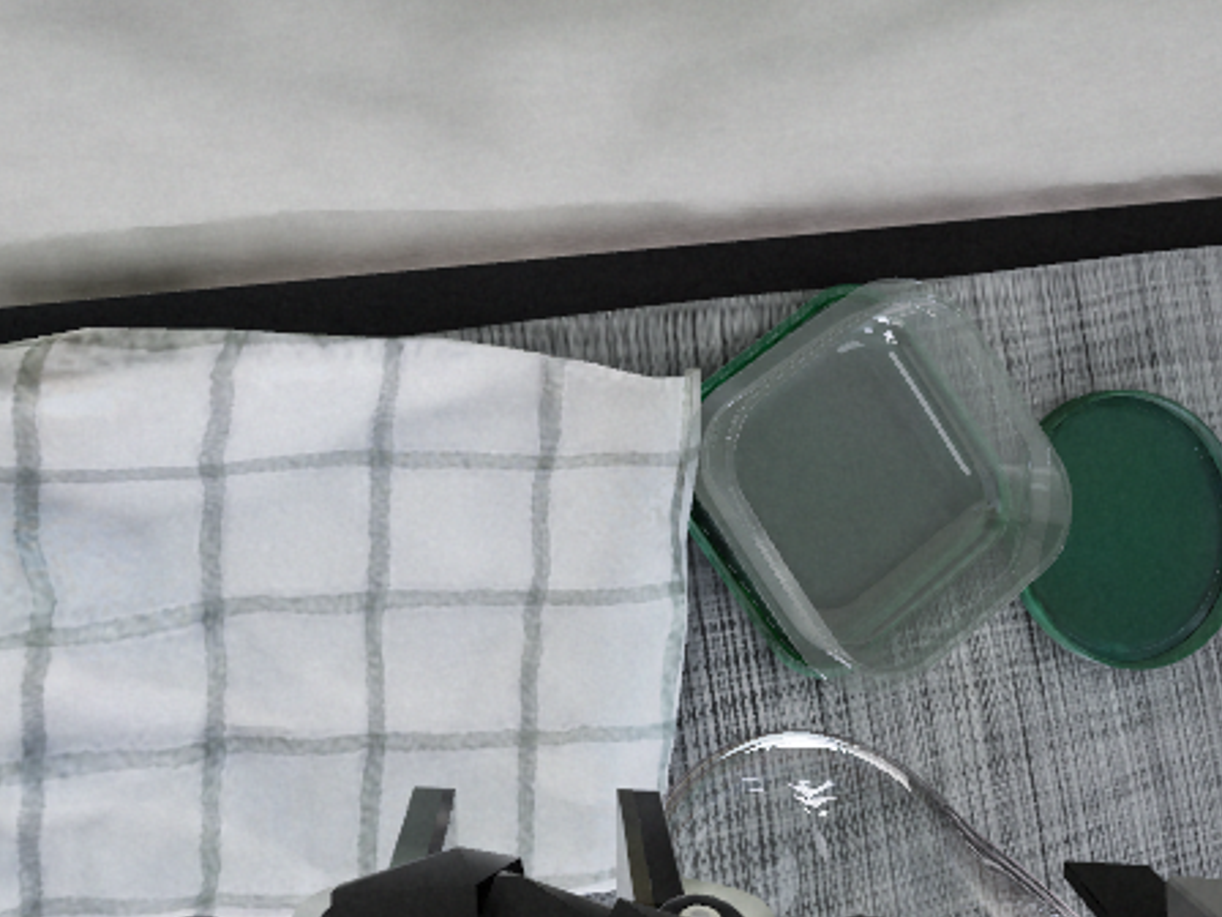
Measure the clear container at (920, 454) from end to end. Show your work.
Real span ≈ 8.9 cm
Endpoints: (787, 338), (979, 627)
Apparent span = √((979 - 787)² + (627 - 338)²) = 347 px
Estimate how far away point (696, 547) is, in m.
0.30
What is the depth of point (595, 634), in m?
0.27
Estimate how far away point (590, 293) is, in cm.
29.8
